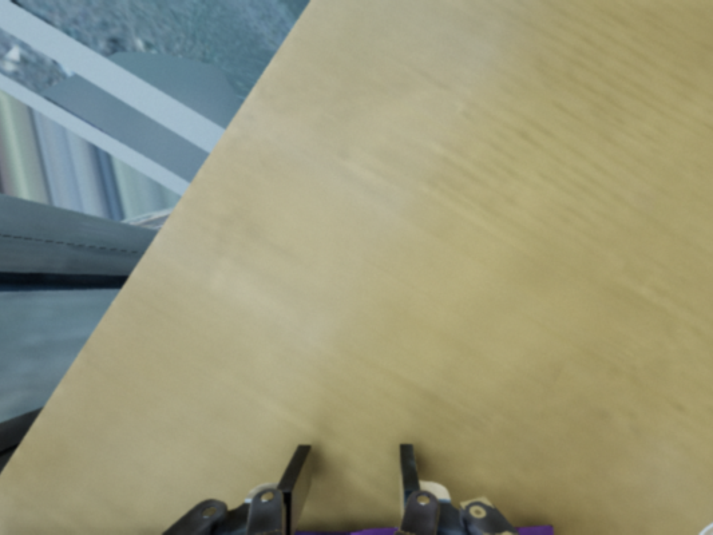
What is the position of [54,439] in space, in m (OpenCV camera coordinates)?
(-0.161, 0.092, 0.180)

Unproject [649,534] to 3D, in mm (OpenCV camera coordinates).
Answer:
(159, 144, 153)

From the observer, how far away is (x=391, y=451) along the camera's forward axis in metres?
0.166

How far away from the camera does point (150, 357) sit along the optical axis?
0.178 m

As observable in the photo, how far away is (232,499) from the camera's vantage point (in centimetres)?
17.1

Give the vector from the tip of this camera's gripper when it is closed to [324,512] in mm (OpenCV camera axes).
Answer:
(-17, 28, 3)

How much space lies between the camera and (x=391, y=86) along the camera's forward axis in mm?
176

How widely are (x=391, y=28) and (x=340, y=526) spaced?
0.279m

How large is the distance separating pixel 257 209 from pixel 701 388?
266mm

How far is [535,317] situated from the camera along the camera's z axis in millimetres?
163

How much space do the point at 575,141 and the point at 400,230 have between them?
0.372ft

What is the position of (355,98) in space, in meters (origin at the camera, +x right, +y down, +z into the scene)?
(0.000, -0.097, 0.177)

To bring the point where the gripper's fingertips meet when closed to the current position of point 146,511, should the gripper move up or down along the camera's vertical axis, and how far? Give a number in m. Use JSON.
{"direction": "down", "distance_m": 0.027}

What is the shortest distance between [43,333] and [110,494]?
0.221 meters

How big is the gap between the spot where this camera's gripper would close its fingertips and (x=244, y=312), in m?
0.101

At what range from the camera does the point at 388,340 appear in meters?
0.169

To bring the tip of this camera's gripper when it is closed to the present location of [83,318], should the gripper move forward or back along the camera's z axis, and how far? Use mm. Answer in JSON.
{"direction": "forward", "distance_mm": 205}

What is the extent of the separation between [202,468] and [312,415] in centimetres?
6.5

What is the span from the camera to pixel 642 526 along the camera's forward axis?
0.153 meters

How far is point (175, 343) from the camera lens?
0.582 ft

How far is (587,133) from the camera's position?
0.166m

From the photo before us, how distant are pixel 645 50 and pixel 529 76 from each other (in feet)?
0.232
